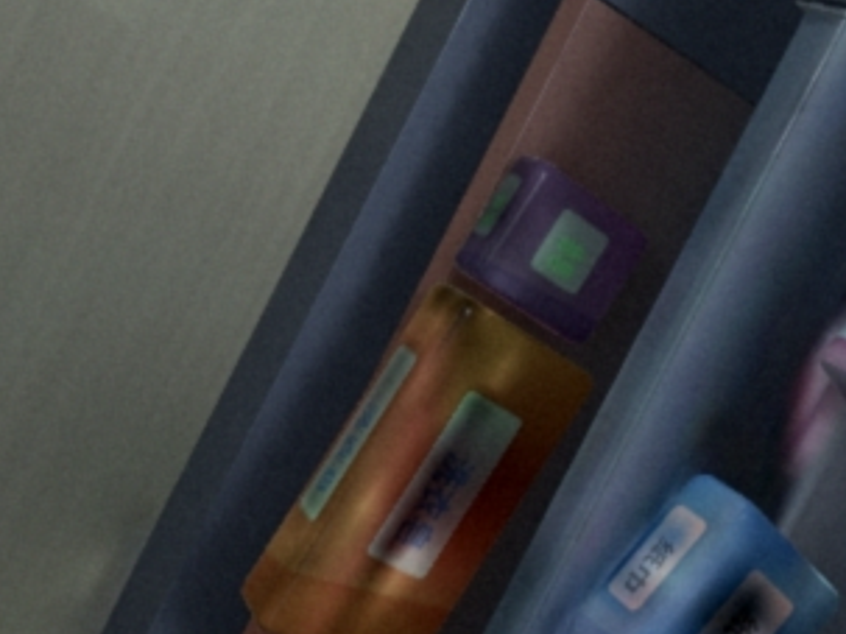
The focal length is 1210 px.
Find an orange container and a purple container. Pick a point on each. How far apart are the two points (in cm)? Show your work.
Orange container: pixel (383, 582), depth ≈ 101.8 cm
Purple container: pixel (587, 244), depth ≈ 103.3 cm
Difference across the image ≈ 33.3 cm
Depth difference = 103.3 - 101.8 = 1.5 cm
Straight-line distance = √(difference across the image² + depth difference²) = √(33.3² + 1.5²) = 33.3 cm
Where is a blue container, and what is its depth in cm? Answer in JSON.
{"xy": [727, 618], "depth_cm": 75.7}
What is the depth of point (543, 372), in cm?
102.6
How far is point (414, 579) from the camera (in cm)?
103.0
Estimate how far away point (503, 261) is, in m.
1.004
